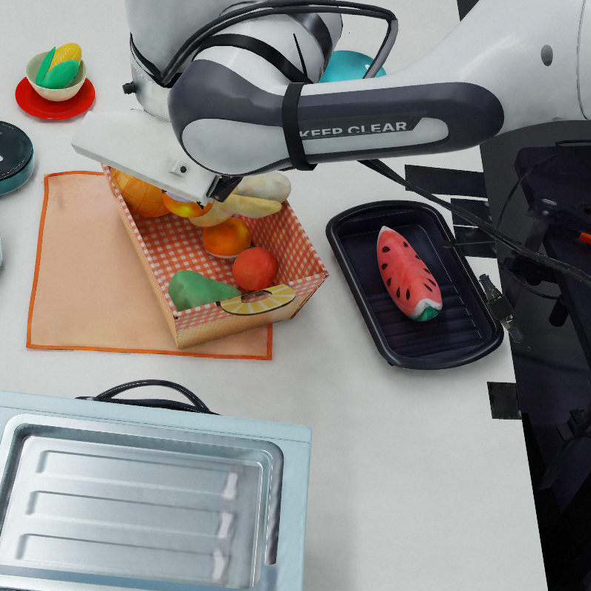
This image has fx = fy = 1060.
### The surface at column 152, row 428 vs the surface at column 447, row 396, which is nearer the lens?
The surface at column 152, row 428 is the nearer one.

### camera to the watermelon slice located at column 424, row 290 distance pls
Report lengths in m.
It's roughly 1.201 metres from the lens.

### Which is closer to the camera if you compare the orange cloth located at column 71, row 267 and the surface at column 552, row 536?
The orange cloth located at column 71, row 267 is in front.

